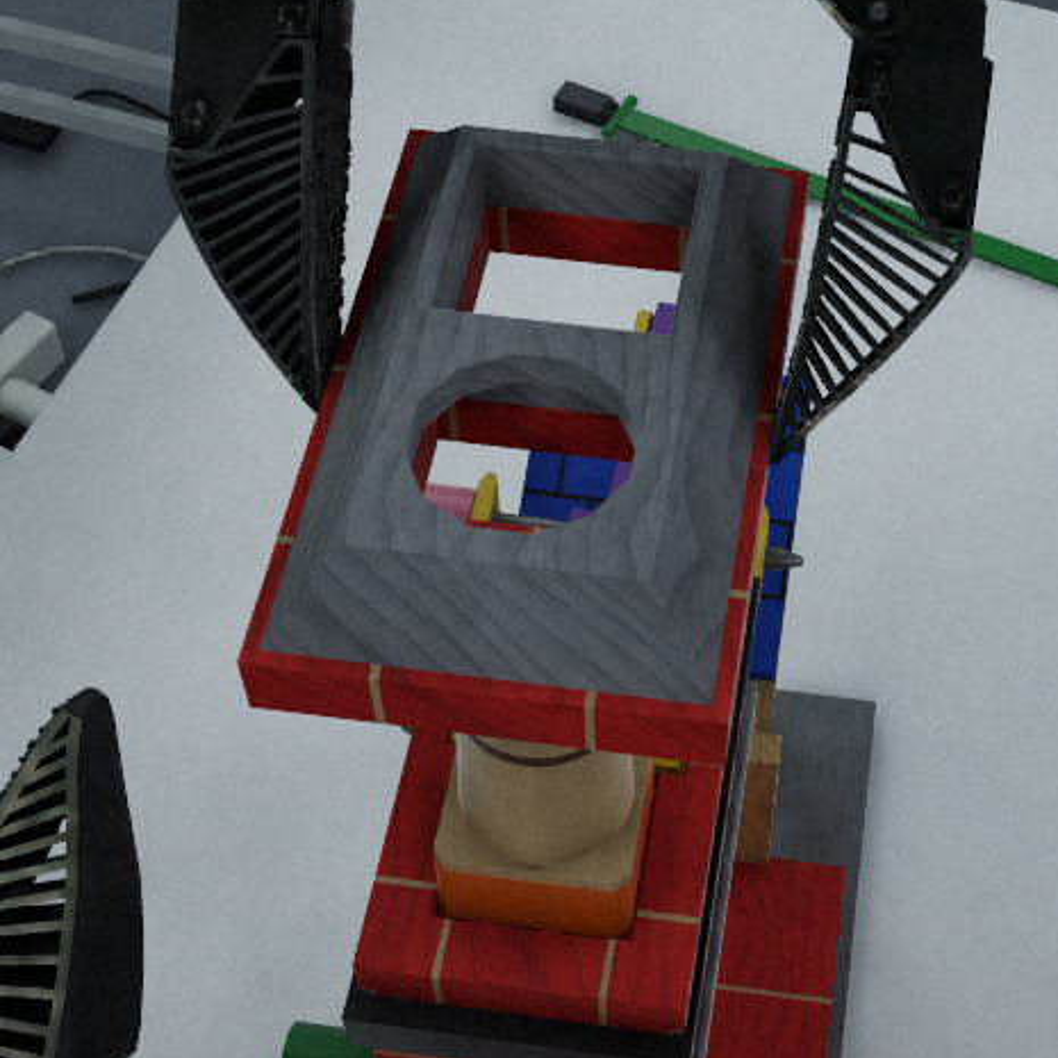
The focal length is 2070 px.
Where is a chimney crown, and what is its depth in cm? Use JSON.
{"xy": [615, 676], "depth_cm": 34.0}
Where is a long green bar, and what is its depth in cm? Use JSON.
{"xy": [979, 246], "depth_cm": 93.8}
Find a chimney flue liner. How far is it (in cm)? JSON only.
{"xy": [497, 908], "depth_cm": 44.7}
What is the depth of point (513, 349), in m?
0.365
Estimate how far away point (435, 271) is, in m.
0.375
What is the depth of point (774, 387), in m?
0.382
